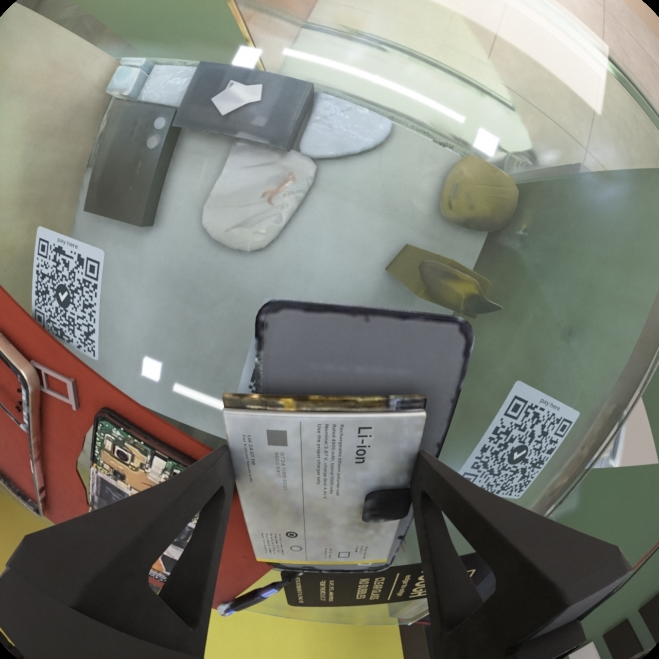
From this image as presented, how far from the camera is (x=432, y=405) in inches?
4.31

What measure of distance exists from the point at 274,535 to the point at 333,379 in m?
0.075

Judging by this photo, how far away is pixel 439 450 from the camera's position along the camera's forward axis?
11.6 centimetres

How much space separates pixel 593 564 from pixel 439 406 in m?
0.083

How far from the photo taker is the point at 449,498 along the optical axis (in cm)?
6.8

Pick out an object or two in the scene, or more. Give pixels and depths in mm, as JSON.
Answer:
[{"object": "small sim tray", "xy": [72, 395], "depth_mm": 107}, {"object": "white battery", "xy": [327, 475], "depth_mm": 99}]

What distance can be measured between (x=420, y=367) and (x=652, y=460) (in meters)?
0.587

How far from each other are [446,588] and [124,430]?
0.135m

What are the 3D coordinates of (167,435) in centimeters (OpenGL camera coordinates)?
(-6.9, -4.5, -11.6)

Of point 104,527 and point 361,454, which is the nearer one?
point 104,527

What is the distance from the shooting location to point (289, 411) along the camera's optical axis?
0.300ft

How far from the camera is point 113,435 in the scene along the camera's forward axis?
111mm

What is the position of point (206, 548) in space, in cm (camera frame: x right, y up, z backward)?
(-3.7, -6.5, -7.2)

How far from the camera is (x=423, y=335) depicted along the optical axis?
100 mm

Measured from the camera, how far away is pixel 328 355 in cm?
10.2

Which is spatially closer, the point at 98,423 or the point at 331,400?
the point at 331,400

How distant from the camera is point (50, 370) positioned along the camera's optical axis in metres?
0.104

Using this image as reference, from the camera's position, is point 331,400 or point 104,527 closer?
point 104,527
